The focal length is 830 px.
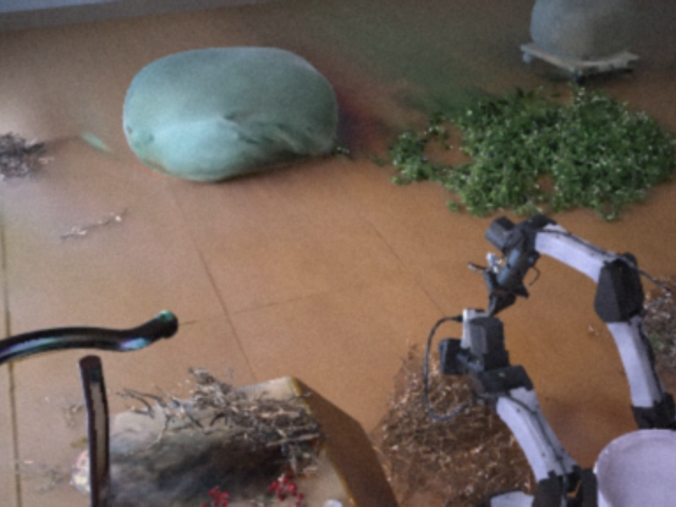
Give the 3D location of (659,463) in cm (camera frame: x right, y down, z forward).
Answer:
(59.8, 39.2, 153.4)

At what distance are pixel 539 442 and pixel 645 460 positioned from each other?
0.34 metres

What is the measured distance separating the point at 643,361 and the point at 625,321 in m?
0.10

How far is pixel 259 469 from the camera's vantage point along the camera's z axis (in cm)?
141.4

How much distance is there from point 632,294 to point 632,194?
4.799ft

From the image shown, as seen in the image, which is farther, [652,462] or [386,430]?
[386,430]

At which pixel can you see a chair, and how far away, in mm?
[53,340], 1169 mm

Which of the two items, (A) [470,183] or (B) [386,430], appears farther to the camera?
(A) [470,183]

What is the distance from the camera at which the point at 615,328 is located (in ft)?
5.68

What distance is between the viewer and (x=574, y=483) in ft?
4.29

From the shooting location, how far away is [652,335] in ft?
7.49

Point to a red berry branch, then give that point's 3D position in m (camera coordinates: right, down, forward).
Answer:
(224, 504), at (-0.178, 0.393, 1.313)

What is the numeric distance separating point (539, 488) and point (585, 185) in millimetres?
1975

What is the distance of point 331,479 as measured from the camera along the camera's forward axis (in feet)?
4.56

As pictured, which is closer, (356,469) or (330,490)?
(330,490)

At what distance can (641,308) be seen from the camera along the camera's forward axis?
1730mm

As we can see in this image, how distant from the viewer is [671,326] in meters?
2.32

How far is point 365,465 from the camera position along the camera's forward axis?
5.172ft

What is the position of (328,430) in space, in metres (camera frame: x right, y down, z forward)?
(-0.018, 0.325, 1.535)
